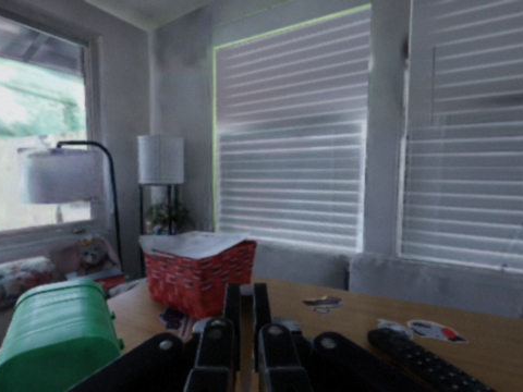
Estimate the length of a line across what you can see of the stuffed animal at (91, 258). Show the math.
Actual size: about 14.8 cm
Edge pixels: (88, 246), (95, 272)
Apparent size = sqrt((95 - 88)^2 + (272 - 246)^2) = 27 px
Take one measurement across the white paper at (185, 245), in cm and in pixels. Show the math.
Actual size: about 13.6 cm
Edge pixels: (140, 245), (235, 245)
Apparent size = 235 - 140 = 95 px
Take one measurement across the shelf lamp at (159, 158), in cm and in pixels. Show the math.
Actual size: about 32.5 cm
Edge pixels: (159, 134), (159, 186)
Apparent size = 186 - 134 = 52 px
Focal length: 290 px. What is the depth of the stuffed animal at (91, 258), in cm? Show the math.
Distance from the camera = focal length * actual size / apparent size = 290 * 14.8 / 27 = 159.0 cm
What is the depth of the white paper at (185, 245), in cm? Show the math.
Distance from the camera = focal length * actual size / apparent size = 290 * 13.6 / 95 = 41.5 cm
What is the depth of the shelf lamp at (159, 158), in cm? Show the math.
Distance from the camera = focal length * actual size / apparent size = 290 * 32.5 / 52 = 181.2 cm
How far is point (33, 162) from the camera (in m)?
1.271
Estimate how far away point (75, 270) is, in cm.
161.4
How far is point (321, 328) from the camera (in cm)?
37.5
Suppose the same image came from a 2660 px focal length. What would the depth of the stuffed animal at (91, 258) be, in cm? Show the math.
Distance from the camera = focal length * actual size / apparent size = 2660 * 14.8 / 27 = 1458.1 cm
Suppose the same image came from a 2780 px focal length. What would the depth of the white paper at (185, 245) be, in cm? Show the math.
Distance from the camera = focal length * actual size / apparent size = 2780 * 13.6 / 95 = 398.0 cm
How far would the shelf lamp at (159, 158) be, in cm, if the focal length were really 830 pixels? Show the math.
Distance from the camera = focal length * actual size / apparent size = 830 * 32.5 / 52 = 518.8 cm
